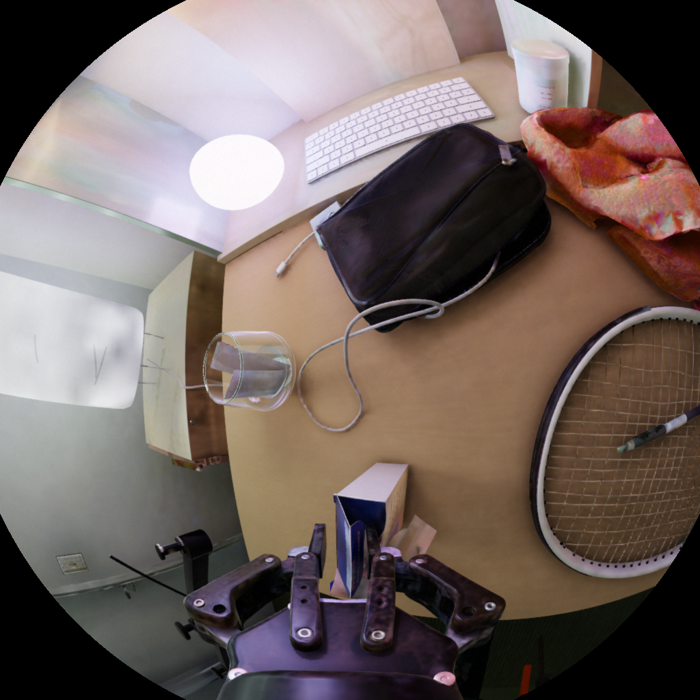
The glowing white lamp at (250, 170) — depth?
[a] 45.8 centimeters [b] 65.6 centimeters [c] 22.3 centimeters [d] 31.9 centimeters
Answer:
d
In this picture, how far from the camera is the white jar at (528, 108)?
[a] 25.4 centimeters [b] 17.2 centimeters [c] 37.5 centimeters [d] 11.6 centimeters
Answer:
b
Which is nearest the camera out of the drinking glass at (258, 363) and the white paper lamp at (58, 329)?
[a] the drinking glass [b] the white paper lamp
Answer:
a
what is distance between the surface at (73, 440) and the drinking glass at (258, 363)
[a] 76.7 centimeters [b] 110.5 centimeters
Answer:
b
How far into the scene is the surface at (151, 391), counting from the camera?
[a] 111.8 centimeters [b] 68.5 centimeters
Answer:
b
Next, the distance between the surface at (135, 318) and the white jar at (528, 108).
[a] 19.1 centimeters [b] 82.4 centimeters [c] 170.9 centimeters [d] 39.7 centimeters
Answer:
b
